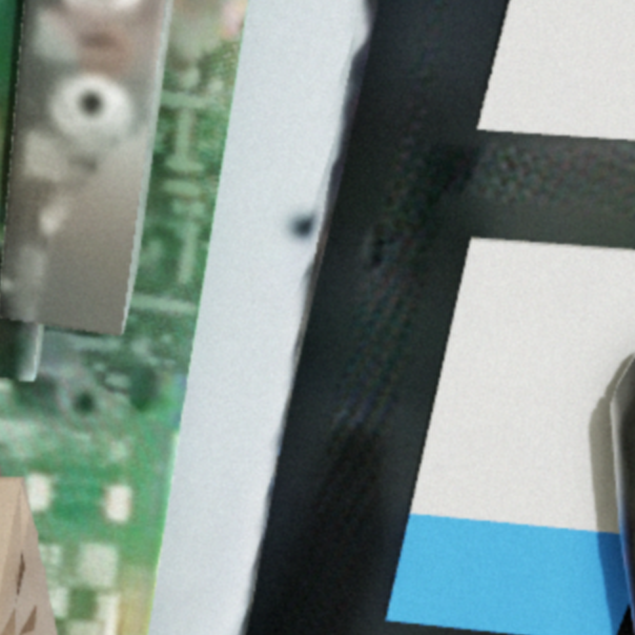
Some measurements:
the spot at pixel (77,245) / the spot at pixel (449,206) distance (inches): 1.9
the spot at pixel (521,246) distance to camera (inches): 7.8
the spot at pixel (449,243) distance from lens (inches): 7.8
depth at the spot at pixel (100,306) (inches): 6.8
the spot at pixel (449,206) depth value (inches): 7.7
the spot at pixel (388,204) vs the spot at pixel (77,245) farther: spot at pixel (388,204)
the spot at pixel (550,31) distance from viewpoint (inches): 7.2
